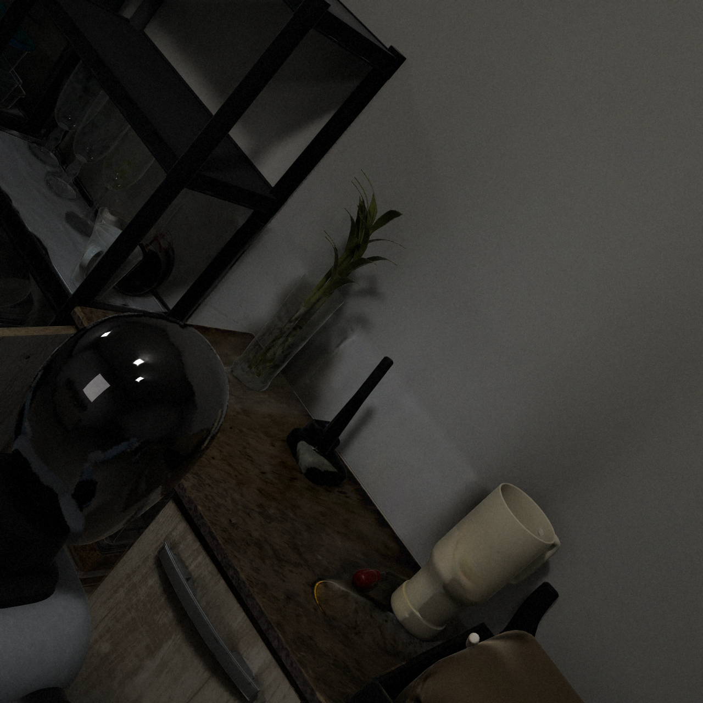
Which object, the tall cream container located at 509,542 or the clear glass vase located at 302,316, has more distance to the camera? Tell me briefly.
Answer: The clear glass vase is further away.
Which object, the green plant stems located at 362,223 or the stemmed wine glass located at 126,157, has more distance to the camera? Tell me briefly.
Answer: The stemmed wine glass is further away.
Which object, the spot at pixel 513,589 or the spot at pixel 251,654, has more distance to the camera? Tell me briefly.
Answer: The spot at pixel 513,589 is further away.
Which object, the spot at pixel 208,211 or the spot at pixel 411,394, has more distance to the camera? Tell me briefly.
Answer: The spot at pixel 208,211 is further away.
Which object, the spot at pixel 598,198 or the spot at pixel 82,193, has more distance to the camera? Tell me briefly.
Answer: The spot at pixel 82,193 is further away.
